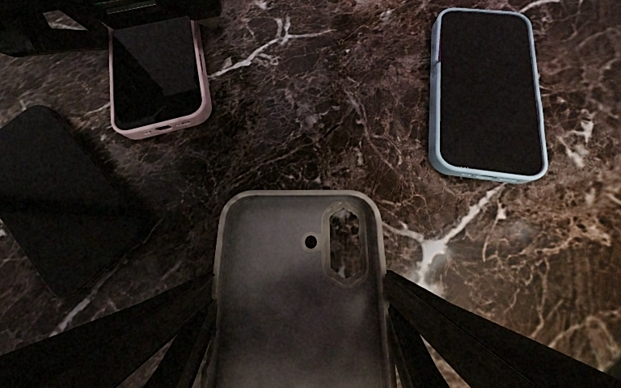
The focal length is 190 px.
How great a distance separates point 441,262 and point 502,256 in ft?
0.139

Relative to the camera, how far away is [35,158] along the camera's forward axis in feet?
0.479

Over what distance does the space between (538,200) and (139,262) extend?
0.960ft

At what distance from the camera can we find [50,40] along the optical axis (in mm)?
129

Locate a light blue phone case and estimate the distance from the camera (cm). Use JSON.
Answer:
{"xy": [450, 170], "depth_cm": 13.8}

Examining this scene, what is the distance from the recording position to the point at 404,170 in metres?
0.149

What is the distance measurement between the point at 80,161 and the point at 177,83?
0.092 metres

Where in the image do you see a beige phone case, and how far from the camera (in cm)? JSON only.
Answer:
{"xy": [344, 335], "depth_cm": 8.6}

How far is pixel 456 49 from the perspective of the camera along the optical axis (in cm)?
15.9

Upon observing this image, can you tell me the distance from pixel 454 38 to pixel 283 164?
0.178 m

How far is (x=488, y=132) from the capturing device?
5.59 inches

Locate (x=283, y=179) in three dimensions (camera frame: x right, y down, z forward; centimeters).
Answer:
(-2.1, -1.2, 15.0)

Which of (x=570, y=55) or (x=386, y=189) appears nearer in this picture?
(x=386, y=189)

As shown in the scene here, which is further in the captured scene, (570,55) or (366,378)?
(570,55)

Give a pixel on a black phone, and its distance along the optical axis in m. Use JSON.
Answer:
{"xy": [472, 82], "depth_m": 0.152}

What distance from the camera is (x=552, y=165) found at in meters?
0.147

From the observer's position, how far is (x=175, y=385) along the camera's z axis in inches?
2.41

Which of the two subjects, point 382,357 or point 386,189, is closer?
point 382,357

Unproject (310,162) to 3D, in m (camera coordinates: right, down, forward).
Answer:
(0.000, -0.025, 0.152)

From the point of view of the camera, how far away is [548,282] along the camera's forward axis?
0.129m

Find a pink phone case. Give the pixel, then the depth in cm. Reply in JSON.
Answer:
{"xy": [189, 119], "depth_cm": 14.9}
